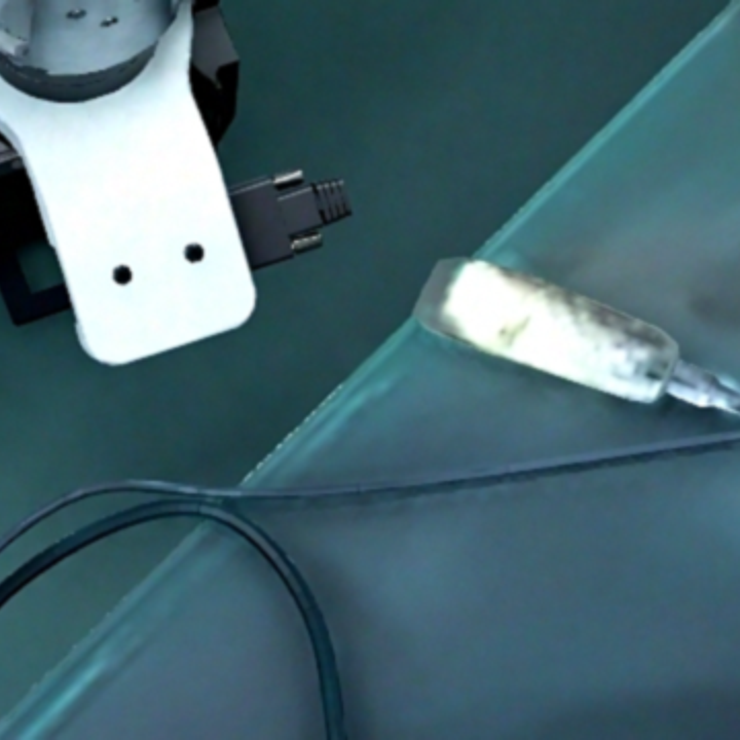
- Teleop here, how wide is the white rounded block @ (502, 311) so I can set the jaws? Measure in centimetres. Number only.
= 1.9
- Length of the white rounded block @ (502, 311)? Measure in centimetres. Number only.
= 7.7
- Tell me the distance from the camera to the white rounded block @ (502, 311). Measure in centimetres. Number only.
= 110.8
